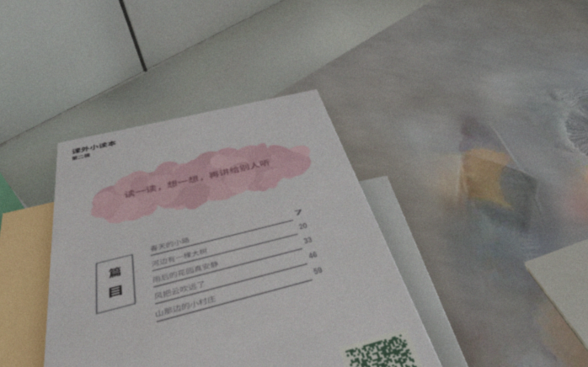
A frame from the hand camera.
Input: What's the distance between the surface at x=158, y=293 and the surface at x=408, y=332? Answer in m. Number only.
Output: 0.122
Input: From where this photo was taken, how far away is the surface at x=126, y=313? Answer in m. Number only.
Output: 0.257
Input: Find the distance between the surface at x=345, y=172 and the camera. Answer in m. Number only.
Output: 0.307
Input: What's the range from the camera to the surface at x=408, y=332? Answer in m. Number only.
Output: 0.240
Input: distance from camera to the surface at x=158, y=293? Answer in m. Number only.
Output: 0.263
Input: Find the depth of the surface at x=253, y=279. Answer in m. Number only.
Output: 0.264
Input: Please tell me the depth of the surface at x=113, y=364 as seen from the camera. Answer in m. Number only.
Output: 0.241
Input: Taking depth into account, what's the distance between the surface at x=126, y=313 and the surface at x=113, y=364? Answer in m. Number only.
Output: 0.025
